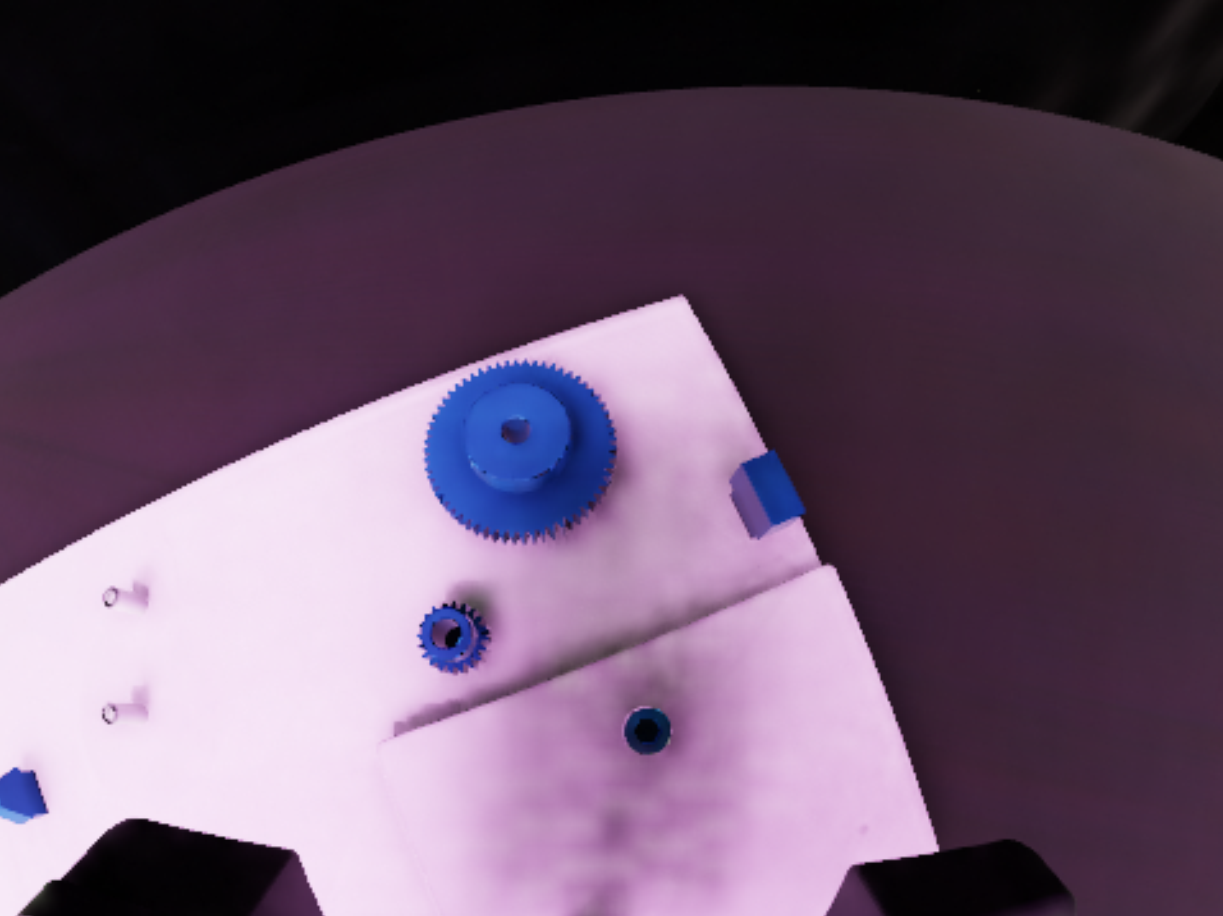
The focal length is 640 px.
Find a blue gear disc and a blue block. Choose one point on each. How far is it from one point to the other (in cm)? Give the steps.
Blue gear disc: at (536, 484), depth ≈ 19.5 cm
Blue block: at (753, 479), depth ≈ 18.0 cm
Offset in the image plane ≈ 6.3 cm
Depth offset = 19.5 - 18.0 = 1.5 cm
Straight-line distance = √(offset in the image plane² + depth offset²) = √(6.3² + 1.5²) = 6.5 cm
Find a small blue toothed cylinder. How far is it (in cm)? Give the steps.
Pixel: (433, 643)
Opposite edges: (446, 672), (463, 604)
Apparent size = √((463 - 446)² + (672 - 604)²) = 70 px
Physical size ≈ 2.1 cm
Depth = focal length · physical size / apparent size = 640 · 2.1 / 70 = 19.2 cm
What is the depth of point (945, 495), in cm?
21.2
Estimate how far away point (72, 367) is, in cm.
23.8
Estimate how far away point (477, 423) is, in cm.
19.3
